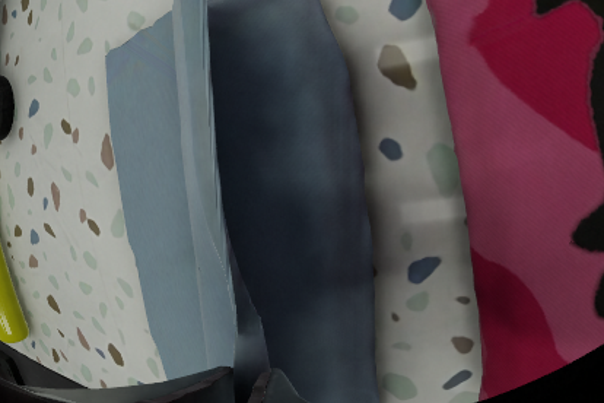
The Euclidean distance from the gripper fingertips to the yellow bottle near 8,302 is 0.32 metres.
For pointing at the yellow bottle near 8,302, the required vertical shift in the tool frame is down.
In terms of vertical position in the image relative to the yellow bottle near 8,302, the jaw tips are further down.
